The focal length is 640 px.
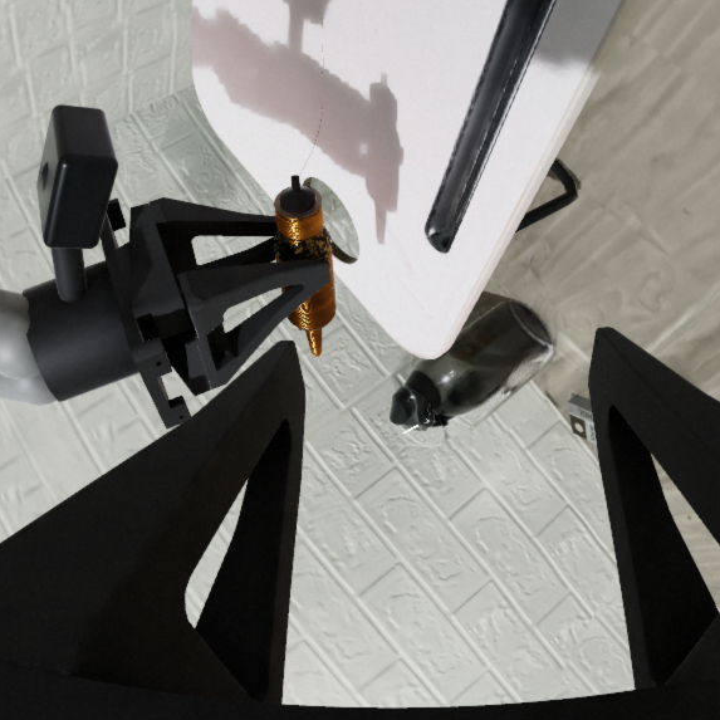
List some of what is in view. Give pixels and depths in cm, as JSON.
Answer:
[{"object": "dark water bottle", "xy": [490, 367], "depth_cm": 78.1}]

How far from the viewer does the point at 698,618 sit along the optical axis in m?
0.087

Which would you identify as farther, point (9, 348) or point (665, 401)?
point (9, 348)

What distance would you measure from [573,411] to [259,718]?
2.814 ft

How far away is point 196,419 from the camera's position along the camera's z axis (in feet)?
0.279

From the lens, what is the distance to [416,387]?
2.560 feet

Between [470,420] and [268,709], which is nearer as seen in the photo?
[268,709]

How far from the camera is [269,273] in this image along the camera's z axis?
28.7 centimetres

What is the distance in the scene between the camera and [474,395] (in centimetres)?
76.9

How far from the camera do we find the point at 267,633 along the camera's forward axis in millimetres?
96

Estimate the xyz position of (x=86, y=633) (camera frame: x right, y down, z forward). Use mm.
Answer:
(-23, 23, 47)

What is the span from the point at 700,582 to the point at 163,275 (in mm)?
239

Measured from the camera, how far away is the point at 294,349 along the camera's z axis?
0.116 metres

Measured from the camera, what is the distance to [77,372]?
0.270 meters

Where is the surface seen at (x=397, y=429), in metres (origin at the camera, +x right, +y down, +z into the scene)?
(0.046, 0.086, 0.795)

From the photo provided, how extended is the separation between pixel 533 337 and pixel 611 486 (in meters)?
0.730

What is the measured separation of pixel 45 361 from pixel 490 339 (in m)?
0.617

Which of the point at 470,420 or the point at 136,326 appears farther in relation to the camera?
the point at 470,420
